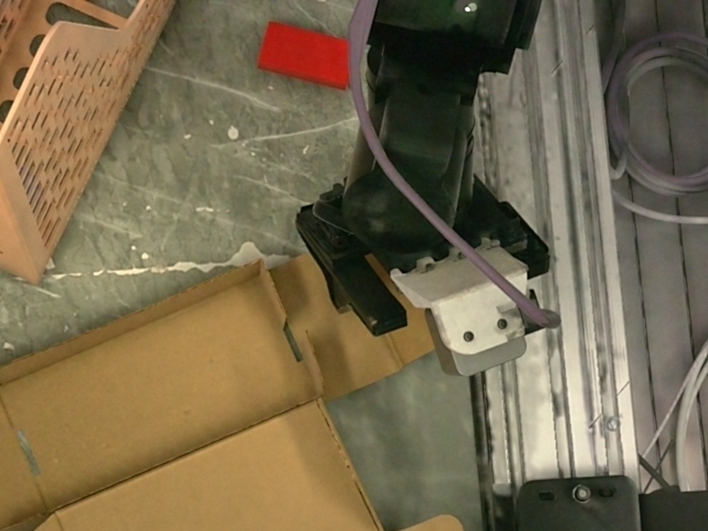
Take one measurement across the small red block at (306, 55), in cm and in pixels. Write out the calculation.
True size ≈ 3.1 cm
Endpoints: (300, 79), (313, 31)
Size in pixels = √((313 - 300)² + (79 - 31)²) = 50 px
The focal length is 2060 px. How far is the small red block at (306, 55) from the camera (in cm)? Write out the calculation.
Depth = focal length × true size / size in pixels = 2060 × 3.1 / 50 = 127.7 cm
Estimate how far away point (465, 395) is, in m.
1.266
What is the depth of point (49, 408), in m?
1.267
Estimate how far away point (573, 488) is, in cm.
121.7
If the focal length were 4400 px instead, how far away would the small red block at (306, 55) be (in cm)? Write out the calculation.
Depth = focal length × true size / size in pixels = 4400 × 3.1 / 50 = 272.8 cm
